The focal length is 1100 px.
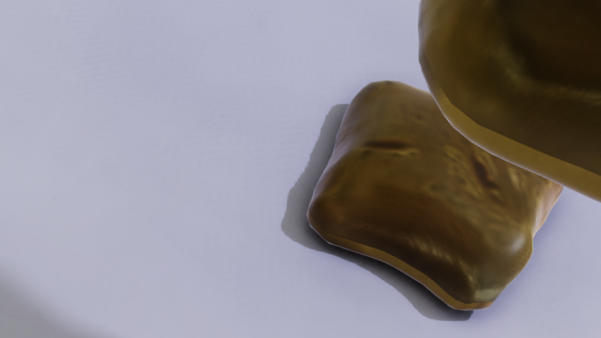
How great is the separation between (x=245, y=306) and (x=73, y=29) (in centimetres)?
12.1

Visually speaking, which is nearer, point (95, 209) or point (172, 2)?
point (95, 209)

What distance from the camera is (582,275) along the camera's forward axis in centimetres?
33.1

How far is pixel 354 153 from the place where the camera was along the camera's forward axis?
318 millimetres

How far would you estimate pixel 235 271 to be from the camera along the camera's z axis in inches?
11.89

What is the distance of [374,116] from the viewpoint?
1.093 feet

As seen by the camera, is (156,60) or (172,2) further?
(172,2)

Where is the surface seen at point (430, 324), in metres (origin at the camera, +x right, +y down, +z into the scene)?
(0.036, 0.043, 0.304)

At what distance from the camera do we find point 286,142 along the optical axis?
34.4 centimetres

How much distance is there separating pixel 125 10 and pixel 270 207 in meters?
0.10

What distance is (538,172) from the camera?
17.6 centimetres

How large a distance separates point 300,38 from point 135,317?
13.7 cm

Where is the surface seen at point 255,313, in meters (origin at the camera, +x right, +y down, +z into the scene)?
(-0.012, 0.038, 0.293)

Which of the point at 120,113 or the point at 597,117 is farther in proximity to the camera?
the point at 120,113

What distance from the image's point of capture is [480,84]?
0.17 metres

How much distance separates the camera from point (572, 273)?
331mm

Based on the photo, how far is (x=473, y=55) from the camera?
0.17m

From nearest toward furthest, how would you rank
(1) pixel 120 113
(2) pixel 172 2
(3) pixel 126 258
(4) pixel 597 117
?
(4) pixel 597 117 < (3) pixel 126 258 < (1) pixel 120 113 < (2) pixel 172 2

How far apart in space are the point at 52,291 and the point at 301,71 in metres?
0.13

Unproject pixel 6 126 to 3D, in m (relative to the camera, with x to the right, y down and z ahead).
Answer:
(-0.085, -0.012, 0.322)

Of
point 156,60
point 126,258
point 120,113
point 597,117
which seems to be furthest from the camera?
point 156,60

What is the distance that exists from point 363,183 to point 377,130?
0.02 meters
